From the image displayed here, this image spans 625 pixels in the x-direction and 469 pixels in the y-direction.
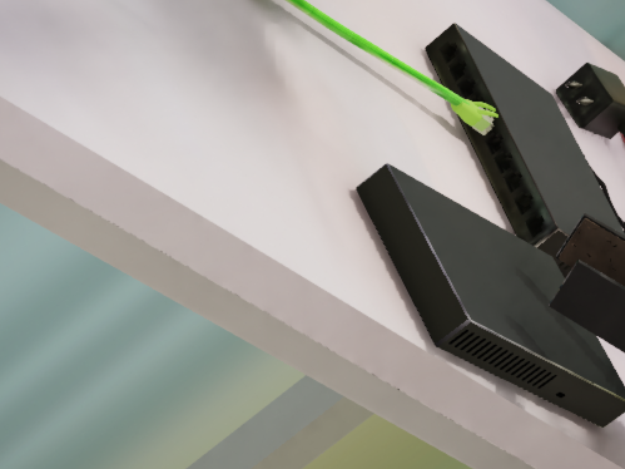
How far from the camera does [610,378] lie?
1526 millimetres

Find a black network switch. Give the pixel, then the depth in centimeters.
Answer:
(517, 342), 144.2 centimeters

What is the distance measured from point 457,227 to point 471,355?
77 millimetres

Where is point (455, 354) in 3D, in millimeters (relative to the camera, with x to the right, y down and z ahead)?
(65, 55, 1428)

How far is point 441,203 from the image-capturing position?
1488 mm

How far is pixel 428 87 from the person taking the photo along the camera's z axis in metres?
1.64

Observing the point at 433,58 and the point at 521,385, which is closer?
the point at 521,385

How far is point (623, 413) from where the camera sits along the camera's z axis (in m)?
1.53

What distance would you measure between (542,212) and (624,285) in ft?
0.38

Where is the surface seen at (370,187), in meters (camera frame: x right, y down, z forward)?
(0.027, -0.022, 1.463)

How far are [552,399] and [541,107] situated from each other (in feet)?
0.96

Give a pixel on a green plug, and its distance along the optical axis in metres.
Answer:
[469,113], 1.655 metres

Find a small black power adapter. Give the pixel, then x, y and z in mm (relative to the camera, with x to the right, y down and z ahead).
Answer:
(588,102), at (165, -79, 1877)

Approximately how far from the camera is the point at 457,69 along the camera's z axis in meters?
1.71

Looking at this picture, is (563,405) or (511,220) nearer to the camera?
(563,405)

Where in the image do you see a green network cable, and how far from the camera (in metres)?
(416, 75), 1.626 metres

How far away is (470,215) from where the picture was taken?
4.967 feet

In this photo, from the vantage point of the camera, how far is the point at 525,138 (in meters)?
1.68

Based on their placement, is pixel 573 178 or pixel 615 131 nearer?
pixel 573 178

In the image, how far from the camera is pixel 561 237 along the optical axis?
5.318ft

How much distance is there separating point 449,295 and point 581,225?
0.12m
